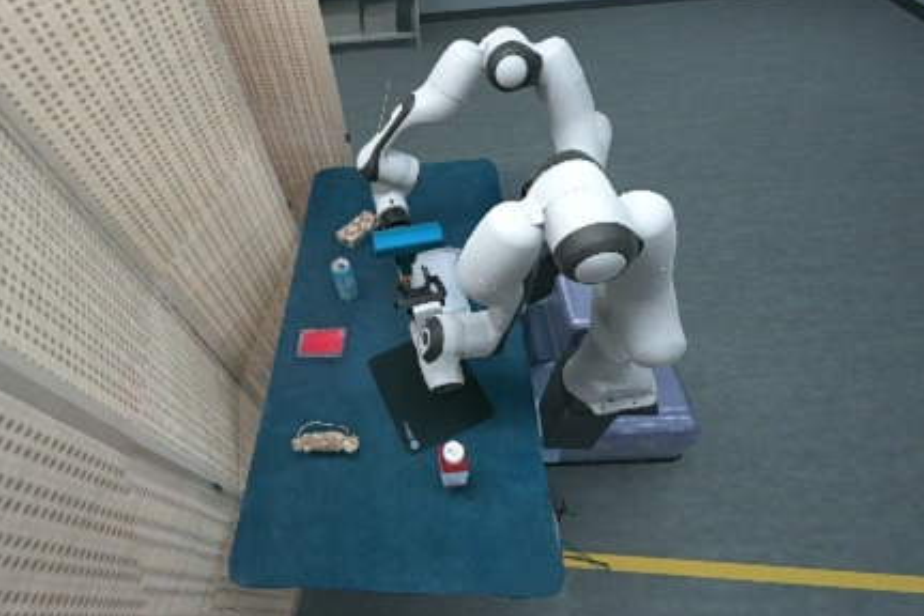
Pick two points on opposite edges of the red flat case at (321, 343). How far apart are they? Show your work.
Actual size ≈ 13.1 cm
Opposite edges: (299, 343), (344, 343)
Size in pixels = 344 − 299 = 45 px
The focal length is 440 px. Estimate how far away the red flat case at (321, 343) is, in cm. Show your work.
Depth = focal length × actual size / size in pixels = 440 × 13.1 / 45 = 128.1 cm
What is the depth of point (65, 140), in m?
0.83
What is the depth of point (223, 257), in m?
1.30
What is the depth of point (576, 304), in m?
1.26
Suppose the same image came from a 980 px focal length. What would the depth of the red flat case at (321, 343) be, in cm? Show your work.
Depth = focal length × actual size / size in pixels = 980 × 13.1 / 45 = 285.3 cm
